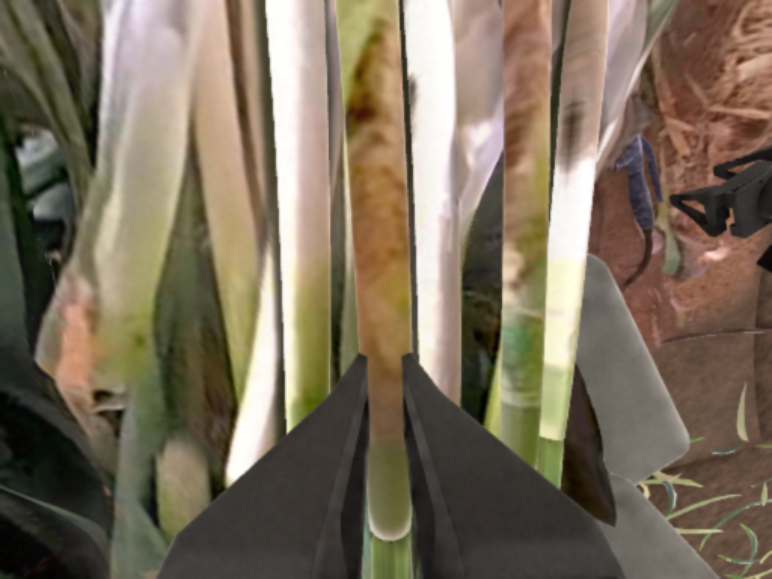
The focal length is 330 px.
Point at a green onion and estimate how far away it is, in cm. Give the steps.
Pixel: (305, 178)
Endpoints: (279, 217), (329, 214)
Span in the image = √((329 - 279)² + (217 - 214)²) = 50 px
Actual span ≈ 1.8 cm
Depth = focal length · actual span / span in the image = 330 · 1.8 / 50 = 11.9 cm
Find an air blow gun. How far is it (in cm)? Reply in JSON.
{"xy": [632, 165], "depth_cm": 52.4}
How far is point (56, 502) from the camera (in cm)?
17.4
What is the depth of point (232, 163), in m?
0.153
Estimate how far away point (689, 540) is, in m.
1.082
